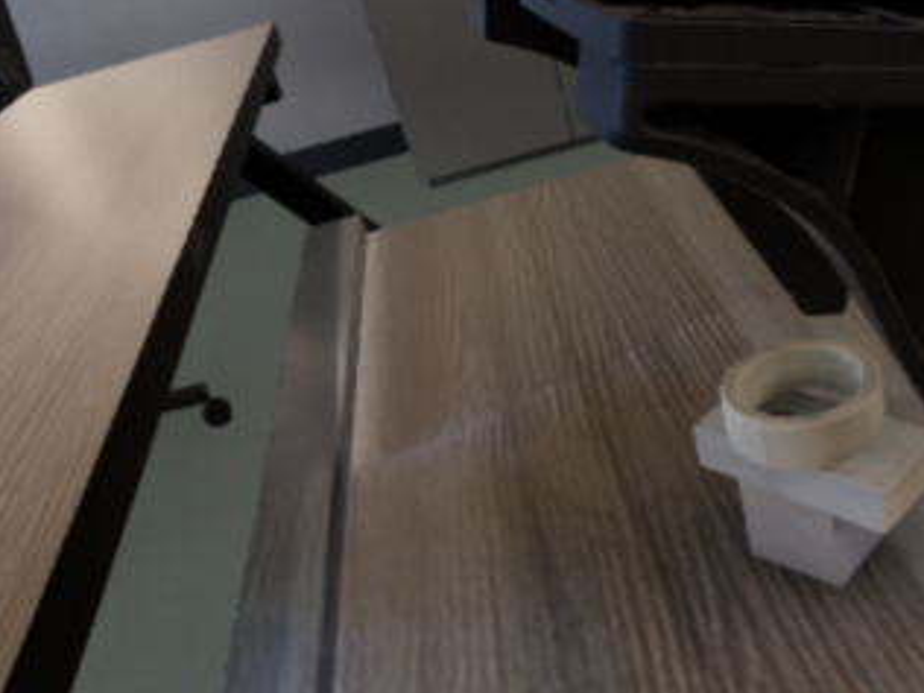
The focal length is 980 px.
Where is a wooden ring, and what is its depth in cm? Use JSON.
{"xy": [788, 437], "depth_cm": 24.9}
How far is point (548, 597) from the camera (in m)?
0.305
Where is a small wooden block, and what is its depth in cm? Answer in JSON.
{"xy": [808, 539], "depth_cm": 27.7}
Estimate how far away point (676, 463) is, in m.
0.345
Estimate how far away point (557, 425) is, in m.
0.383
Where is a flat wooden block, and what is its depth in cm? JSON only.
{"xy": [866, 501], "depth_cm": 24.7}
